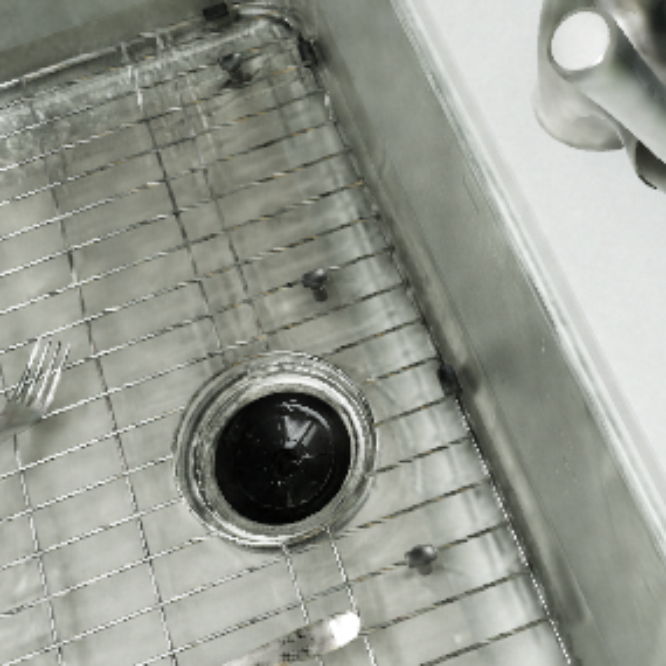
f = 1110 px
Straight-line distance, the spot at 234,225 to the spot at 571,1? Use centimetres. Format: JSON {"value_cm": 39.5}
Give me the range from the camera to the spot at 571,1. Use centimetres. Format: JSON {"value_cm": 38.2}
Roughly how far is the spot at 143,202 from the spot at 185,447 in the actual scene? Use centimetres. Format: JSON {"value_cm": 18.4}
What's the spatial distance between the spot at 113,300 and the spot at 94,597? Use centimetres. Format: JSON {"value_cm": 19.5}
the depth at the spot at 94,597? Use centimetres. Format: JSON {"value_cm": 64.8}
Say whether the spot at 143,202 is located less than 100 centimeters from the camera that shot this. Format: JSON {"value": true}
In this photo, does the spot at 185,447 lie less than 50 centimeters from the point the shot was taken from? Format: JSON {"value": false}
